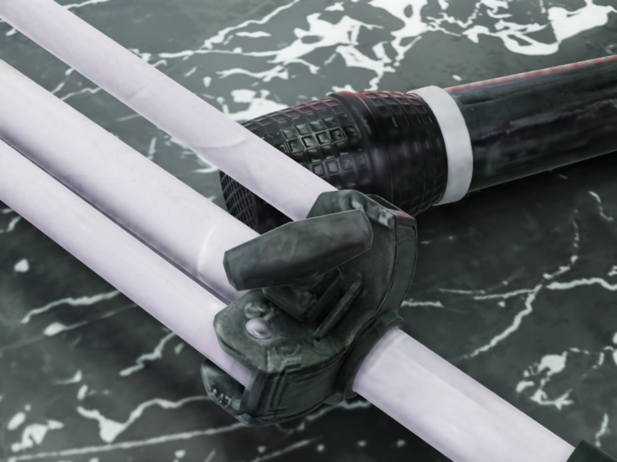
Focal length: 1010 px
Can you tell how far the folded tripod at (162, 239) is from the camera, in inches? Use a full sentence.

The folded tripod at (162, 239) lies at roughly 10.5 inches from the camera.

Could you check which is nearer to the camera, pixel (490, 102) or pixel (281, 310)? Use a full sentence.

In this photo, of pixel (490, 102) and pixel (281, 310), the one closer to the camera is pixel (281, 310).

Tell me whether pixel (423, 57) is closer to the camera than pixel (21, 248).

No.

